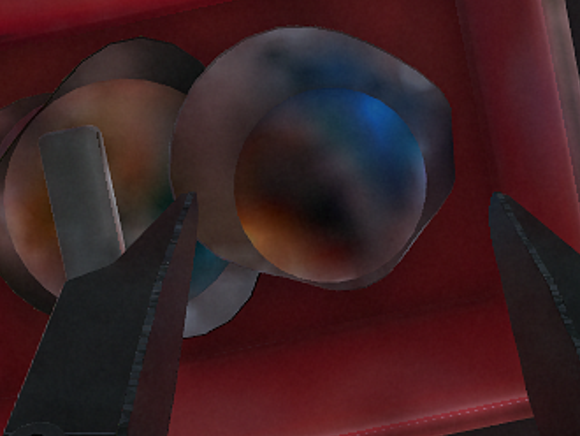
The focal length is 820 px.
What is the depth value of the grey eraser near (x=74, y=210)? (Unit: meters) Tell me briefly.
Depth: 0.176 m.
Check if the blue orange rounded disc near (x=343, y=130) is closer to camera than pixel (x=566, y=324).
no
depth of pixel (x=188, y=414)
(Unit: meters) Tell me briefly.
The depth is 0.172 m.
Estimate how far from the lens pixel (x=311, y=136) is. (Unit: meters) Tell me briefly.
I'd say 0.185 m.
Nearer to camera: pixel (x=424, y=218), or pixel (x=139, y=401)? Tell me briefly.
Pixel (x=139, y=401) is nearer.
